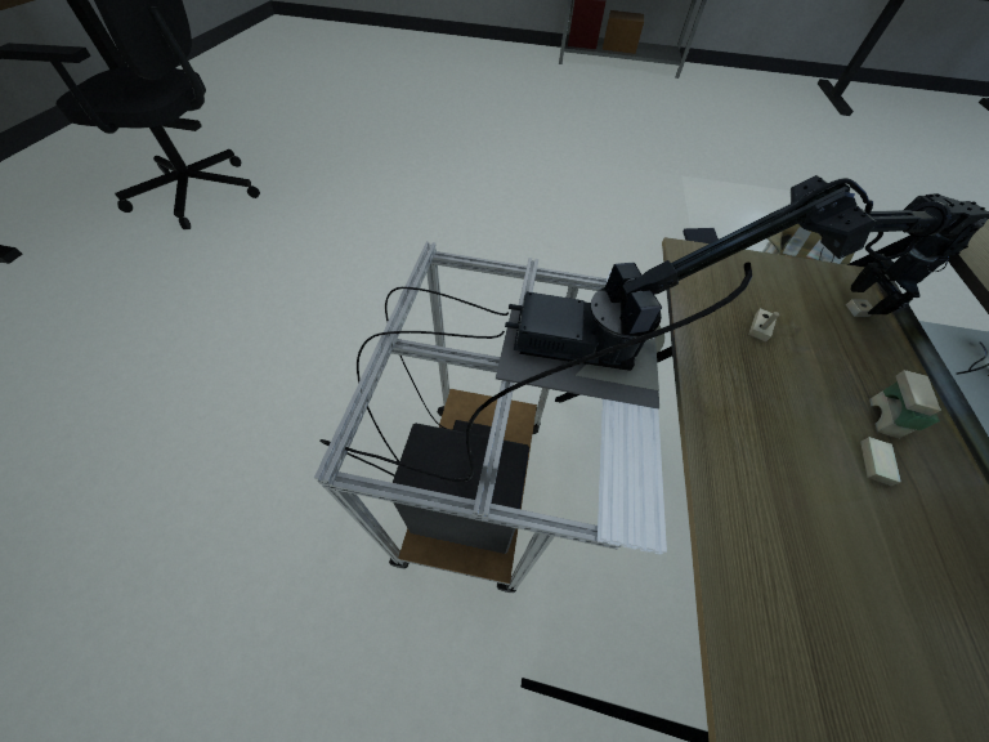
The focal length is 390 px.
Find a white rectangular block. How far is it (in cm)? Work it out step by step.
Position in the image: (913, 383)
Edge pixels: (909, 371), (925, 414)
Apparent size = sqrt((925 - 909)**2 + (414 - 371)**2) = 46 px
Real size ~ 6.3 cm
Depth = focal length * real size / apparent size = 390 * 6.3 / 46 = 53.4 cm
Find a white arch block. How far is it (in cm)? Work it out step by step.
Position in the image: (877, 402)
Edge pixels: (878, 394), (898, 437)
Apparent size = sqrt((898 - 878)**2 + (437 - 394)**2) = 47 px
Real size ~ 6.6 cm
Depth = focal length * real size / apparent size = 390 * 6.6 / 47 = 54.8 cm
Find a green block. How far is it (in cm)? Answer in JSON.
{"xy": [908, 418], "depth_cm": 52.9}
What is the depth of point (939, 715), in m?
0.386
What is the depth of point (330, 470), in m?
0.508
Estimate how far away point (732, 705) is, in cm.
38.4
